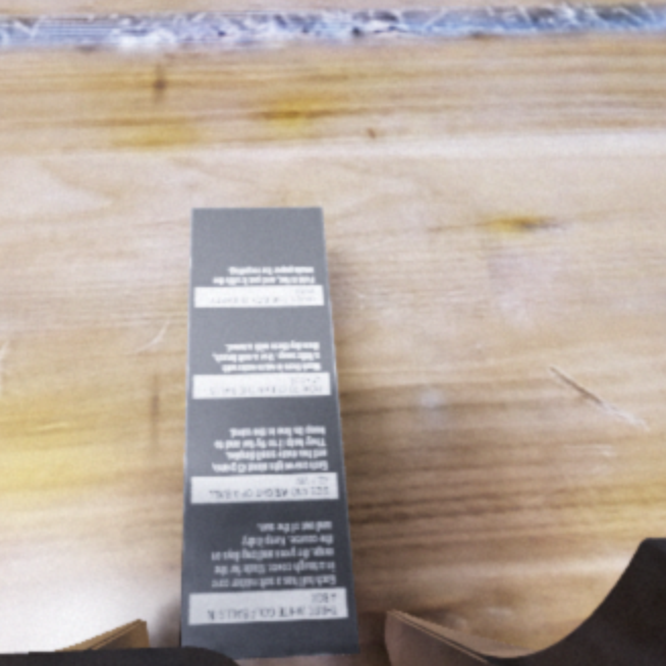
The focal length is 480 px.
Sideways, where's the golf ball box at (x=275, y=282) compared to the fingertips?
0.4 centimetres to the right.
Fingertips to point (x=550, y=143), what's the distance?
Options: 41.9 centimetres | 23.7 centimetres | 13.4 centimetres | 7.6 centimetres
23.7 centimetres
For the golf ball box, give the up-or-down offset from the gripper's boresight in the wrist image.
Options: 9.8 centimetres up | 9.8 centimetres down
9.8 centimetres up
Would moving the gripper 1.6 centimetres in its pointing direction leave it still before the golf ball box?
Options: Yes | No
Yes
